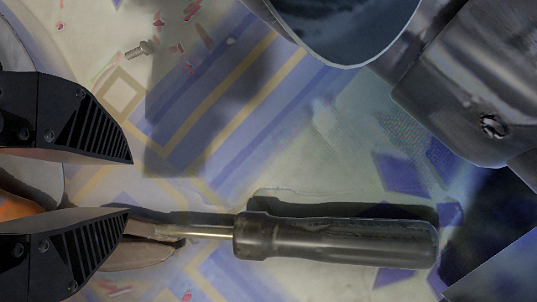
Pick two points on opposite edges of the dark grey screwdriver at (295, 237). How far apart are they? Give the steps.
Real span ≈ 13.4 cm
Endpoints: (155, 229), (438, 246)
Span in pixels = √((438 - 155)² + (246 - 229)²) = 284 px
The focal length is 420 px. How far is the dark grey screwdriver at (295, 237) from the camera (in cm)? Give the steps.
Depth = focal length · real span / span in pixels = 420 · 13.4 / 284 = 19.8 cm
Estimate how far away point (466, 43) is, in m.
0.134
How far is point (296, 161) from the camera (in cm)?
21.8
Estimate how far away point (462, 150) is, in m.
0.165
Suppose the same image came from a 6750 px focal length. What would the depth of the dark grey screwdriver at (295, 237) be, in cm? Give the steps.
Depth = focal length · real span / span in pixels = 6750 · 13.4 / 284 = 318.5 cm
